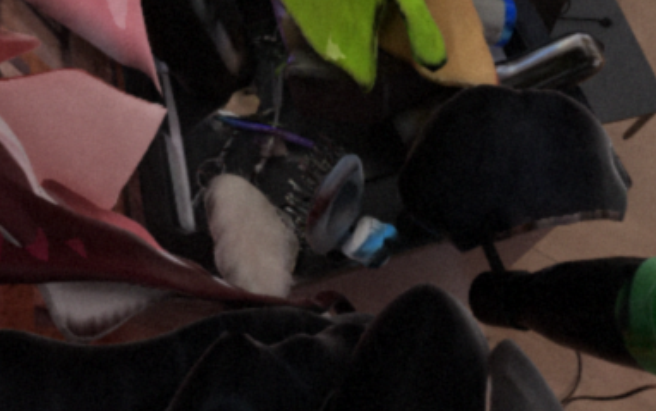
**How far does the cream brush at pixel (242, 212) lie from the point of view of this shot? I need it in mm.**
279 mm

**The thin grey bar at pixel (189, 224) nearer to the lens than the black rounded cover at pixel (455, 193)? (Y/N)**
N

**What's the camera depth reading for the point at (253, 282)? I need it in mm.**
260 mm

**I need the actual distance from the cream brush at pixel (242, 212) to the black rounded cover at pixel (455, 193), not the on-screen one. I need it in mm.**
126 mm

